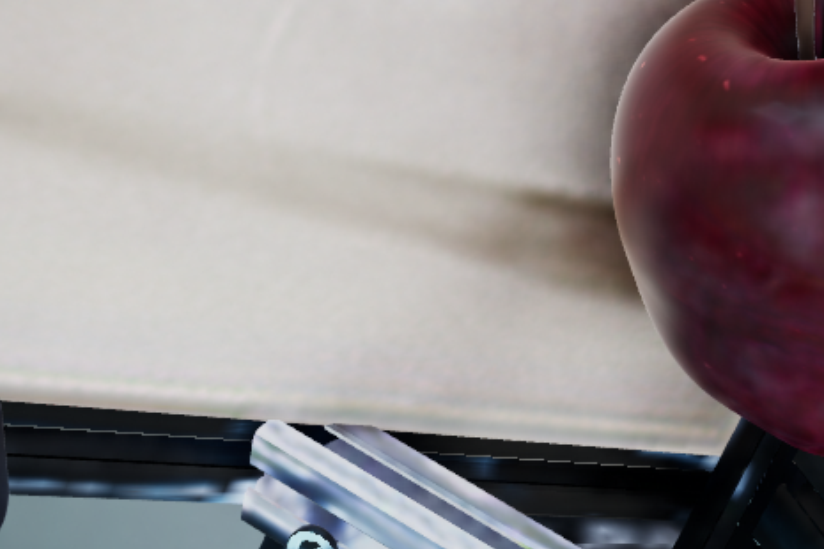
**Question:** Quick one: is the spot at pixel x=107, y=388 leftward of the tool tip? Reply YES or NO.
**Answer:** YES.

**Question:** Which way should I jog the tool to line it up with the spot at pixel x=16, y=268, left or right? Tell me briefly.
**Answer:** From what I can see, left.

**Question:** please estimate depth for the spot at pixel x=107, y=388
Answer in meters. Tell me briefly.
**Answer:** Close to 0.213 m.

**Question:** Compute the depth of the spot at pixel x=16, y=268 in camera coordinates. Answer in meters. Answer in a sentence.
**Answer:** I'd say 0.197 m.

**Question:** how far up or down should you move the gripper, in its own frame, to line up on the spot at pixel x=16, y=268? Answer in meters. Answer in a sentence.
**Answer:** Move the gripper 0.018 m down.

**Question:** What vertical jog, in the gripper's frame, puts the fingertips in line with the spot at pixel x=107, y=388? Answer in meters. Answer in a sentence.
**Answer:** It's 0.042 m down.

